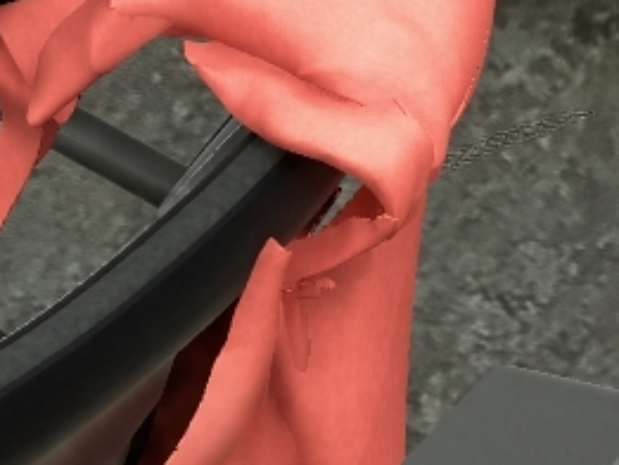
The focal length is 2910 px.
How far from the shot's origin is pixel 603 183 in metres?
2.481

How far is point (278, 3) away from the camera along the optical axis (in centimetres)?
104.8

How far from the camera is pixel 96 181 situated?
242.5 cm

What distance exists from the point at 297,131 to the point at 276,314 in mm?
71

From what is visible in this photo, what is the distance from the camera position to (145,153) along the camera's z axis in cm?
144.1

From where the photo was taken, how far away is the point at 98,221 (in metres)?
2.390

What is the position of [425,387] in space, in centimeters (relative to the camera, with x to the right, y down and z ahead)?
(9.1, 12.2, 228.8)

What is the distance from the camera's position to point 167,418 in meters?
1.124

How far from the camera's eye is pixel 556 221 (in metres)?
2.441

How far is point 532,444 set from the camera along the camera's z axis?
0.536 meters

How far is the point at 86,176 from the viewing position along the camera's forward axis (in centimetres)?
242.8

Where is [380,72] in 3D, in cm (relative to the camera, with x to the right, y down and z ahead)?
(2.5, -5.7, 103.7)

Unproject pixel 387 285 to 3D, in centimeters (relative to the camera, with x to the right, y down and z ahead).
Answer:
(3.1, 2.1, 115.2)

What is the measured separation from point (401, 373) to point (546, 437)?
2.226ft
